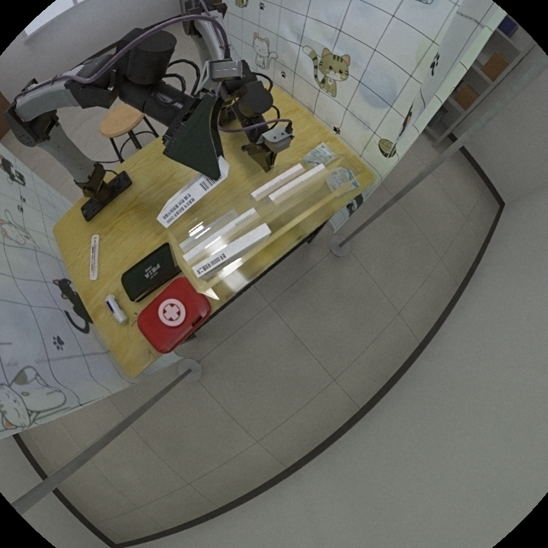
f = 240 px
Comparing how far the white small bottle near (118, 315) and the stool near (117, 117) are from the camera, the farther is the stool.
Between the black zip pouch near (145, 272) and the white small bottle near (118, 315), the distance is 14 centimetres.
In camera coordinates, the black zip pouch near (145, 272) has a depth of 57 centimetres.
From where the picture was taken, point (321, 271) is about 142 centimetres away.
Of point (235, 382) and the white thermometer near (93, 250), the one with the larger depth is point (235, 382).
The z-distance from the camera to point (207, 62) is 21 centimetres.
